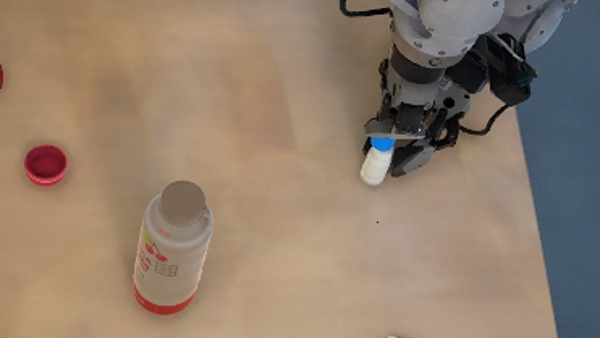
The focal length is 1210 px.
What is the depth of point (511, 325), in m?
1.28
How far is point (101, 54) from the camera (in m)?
1.33
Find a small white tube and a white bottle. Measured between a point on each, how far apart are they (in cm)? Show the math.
Small white tube: at (374, 165), depth: about 129.5 cm
White bottle: at (180, 214), depth: about 104.2 cm
Gap across the image: about 16.2 cm
Depth gap = 129.5 - 104.2 = 25.3 cm
Straight-line distance = sqrt(gap across the image^2 + depth gap^2) = sqrt(16.2^2 + 25.3^2) = 30.0 cm
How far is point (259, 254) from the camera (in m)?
1.25
